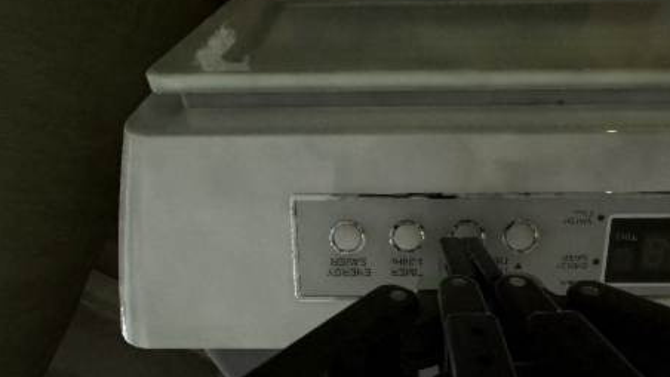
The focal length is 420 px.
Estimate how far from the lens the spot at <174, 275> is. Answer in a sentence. The camera depth at the spot at <174, 275> is 7.7 inches.
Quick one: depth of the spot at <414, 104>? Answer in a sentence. The distance between the lens and the spot at <414, 104> is 7.2 inches.
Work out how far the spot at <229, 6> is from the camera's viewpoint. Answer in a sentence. Measured from the camera, the spot at <229, 6> is 10.3 inches away.
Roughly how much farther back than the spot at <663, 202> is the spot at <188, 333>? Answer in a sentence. The depth of the spot at <188, 333> minus the depth of the spot at <663, 202> comes out to 1.6 inches.
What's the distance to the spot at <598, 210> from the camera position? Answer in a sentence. The estimated depth of the spot at <598, 210> from the camera is 6.5 inches.
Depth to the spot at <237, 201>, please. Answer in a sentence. Along the camera's viewing axis, the spot at <237, 201> is 7.2 inches out.
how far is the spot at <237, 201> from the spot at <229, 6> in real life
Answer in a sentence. A straight line from the spot at <229, 6> to the spot at <237, 201> would be 5.7 inches long.
